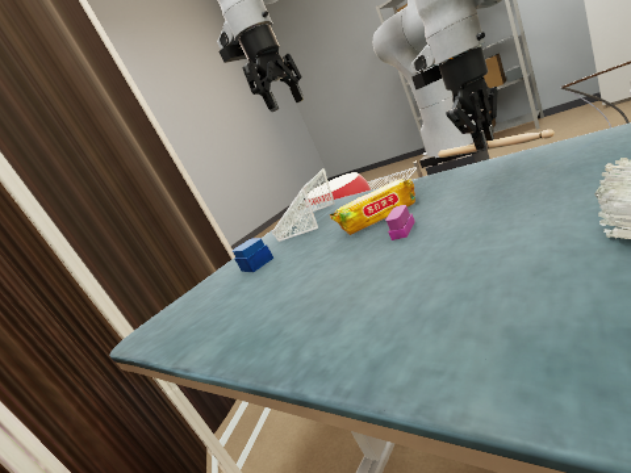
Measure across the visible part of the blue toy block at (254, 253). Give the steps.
Actual size ≈ 8.3 cm
Edge pixels: (238, 264), (267, 245)
Size in the image = sqrt((267 - 238)^2 + (264 - 245)^2) = 35 px
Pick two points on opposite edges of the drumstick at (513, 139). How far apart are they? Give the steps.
Actual size ≈ 11.4 cm
Edge pixels: (488, 145), (554, 132)
Size in the image = sqrt((554 - 488)^2 + (145 - 132)^2) = 67 px
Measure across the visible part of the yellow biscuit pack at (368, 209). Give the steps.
Actual size ≈ 18.4 cm
Edge pixels: (339, 224), (413, 187)
Size in the image = sqrt((413 - 339)^2 + (224 - 187)^2) = 83 px
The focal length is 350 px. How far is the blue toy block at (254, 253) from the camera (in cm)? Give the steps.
Distance from the camera = focal length * actual size / size in the image = 350 * 8.3 / 35 = 83.0 cm
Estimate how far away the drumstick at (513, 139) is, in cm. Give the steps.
Distance from the camera = focal length * actual size / size in the image = 350 * 11.4 / 67 = 59.6 cm
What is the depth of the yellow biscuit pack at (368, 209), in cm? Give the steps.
Distance from the camera = focal length * actual size / size in the image = 350 * 18.4 / 83 = 77.6 cm
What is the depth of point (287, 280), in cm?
68.3
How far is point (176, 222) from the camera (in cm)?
125.7
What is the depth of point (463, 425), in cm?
26.6
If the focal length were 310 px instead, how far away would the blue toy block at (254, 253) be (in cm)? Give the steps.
Distance from the camera = focal length * actual size / size in the image = 310 * 8.3 / 35 = 73.5 cm
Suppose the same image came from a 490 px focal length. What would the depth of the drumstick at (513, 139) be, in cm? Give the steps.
Distance from the camera = focal length * actual size / size in the image = 490 * 11.4 / 67 = 83.4 cm
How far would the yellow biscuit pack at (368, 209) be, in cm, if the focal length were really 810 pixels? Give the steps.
Distance from the camera = focal length * actual size / size in the image = 810 * 18.4 / 83 = 179.6 cm
